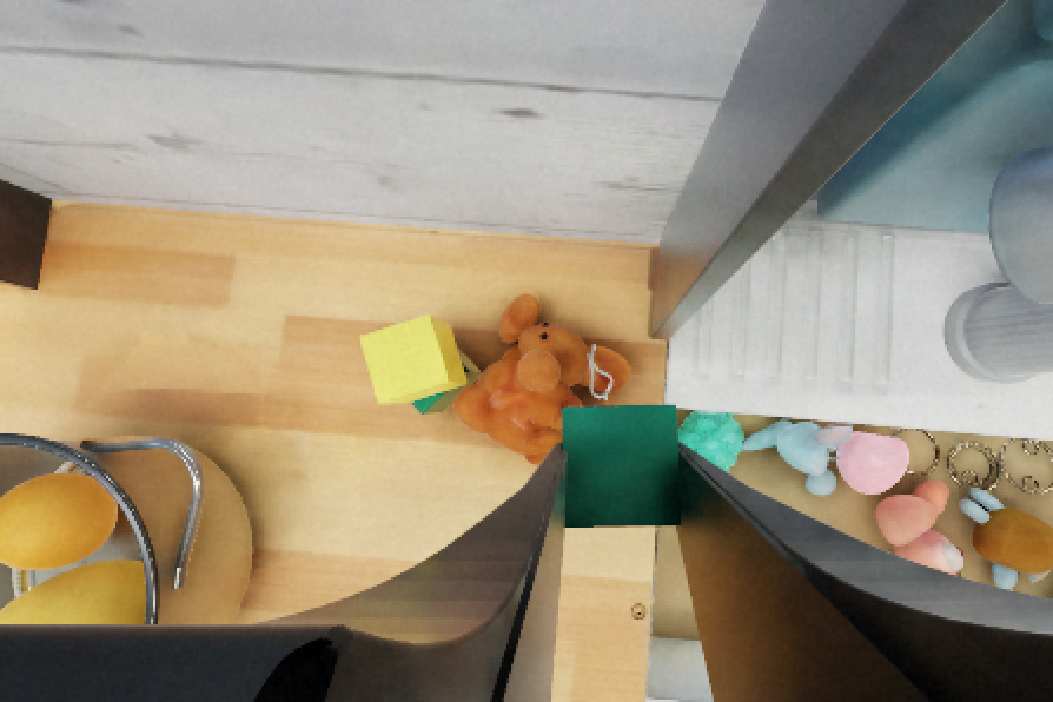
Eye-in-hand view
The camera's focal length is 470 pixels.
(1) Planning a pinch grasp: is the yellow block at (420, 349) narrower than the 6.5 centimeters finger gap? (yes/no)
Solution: yes
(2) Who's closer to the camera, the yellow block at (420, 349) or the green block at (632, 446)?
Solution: the green block
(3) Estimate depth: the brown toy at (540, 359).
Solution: approximately 19 centimeters
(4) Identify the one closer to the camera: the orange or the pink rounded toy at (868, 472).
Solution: the orange
